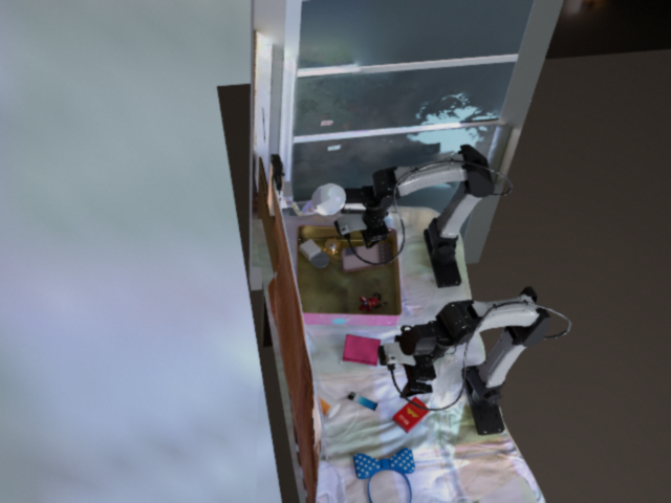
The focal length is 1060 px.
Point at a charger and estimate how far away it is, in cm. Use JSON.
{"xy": [317, 258], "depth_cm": 303.4}
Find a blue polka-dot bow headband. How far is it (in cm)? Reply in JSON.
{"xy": [363, 461], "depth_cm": 269.1}
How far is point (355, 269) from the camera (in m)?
3.032
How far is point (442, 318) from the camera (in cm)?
234.6
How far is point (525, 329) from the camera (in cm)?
248.4
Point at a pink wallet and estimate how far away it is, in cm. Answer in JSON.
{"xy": [367, 349], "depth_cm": 285.7}
